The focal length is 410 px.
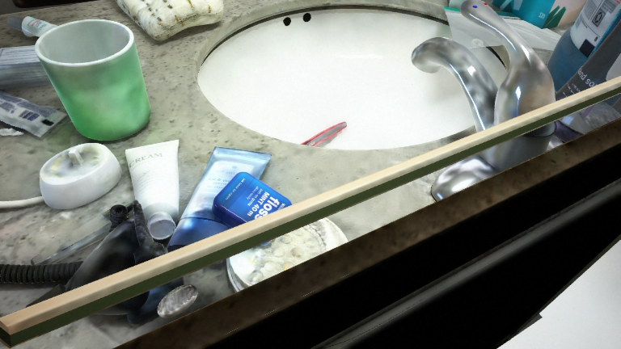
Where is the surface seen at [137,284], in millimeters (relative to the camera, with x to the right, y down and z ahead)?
(-56, 35, 130)

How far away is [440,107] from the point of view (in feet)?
2.12

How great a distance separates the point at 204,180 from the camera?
0.34m

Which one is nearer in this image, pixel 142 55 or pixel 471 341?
pixel 142 55

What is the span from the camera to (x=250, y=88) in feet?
2.01

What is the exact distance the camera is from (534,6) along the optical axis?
58.8 centimetres

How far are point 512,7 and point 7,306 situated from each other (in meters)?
0.71

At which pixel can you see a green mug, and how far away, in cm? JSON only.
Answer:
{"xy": [71, 51], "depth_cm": 37.0}

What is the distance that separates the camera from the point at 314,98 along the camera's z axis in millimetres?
650

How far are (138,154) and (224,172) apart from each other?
3.09 inches

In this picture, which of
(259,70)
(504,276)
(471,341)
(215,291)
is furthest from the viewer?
(471,341)

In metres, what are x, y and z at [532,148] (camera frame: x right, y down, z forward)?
(0.184, -0.022, 0.336)

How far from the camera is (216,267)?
299 mm

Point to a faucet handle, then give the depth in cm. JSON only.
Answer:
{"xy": [528, 68], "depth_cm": 31.5}

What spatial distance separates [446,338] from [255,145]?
1.225ft

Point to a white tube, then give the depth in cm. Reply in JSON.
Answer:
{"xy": [156, 187], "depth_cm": 30.9}

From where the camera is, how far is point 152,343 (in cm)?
17.9

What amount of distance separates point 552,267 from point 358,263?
1.665 ft

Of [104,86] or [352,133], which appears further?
[352,133]

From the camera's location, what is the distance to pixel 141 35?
1.693 feet
